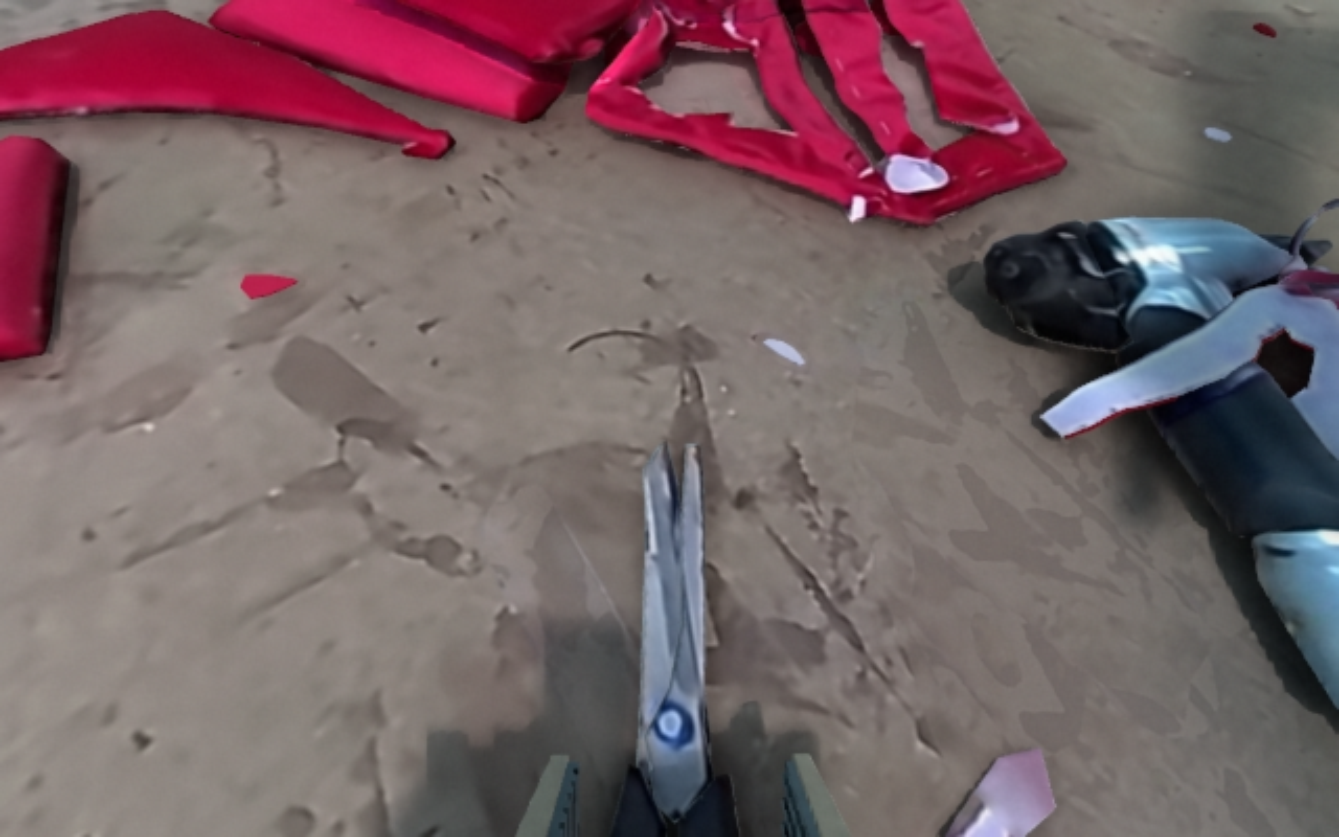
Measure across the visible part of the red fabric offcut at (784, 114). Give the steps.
Real size ≈ 25.8 cm
Edges: (585, 114), (1031, 114)
Apparent size = 1031 - 585 = 446 px
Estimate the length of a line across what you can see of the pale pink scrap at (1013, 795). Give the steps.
Real size ≈ 2.8 cm
Edges: (960, 810), (1050, 786)
Apparent size = √((1050 - 960)² + (810 - 786)²) = 93 px
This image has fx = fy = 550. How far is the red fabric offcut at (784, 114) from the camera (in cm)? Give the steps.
Distance = focal length × real size / apparent size = 550 × 25.8 / 446 = 31.8 cm
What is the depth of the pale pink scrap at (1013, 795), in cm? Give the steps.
Distance = focal length × real size / apparent size = 550 × 2.8 / 93 = 16.6 cm
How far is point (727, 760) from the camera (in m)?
0.166
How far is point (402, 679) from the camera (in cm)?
17.7
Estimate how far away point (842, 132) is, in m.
0.302
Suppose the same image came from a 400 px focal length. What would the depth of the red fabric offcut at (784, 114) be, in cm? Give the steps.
Distance = focal length × real size / apparent size = 400 × 25.8 / 446 = 23.1 cm
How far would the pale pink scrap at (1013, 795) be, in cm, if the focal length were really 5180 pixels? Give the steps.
Distance = focal length × real size / apparent size = 5180 × 2.8 / 93 = 156.0 cm
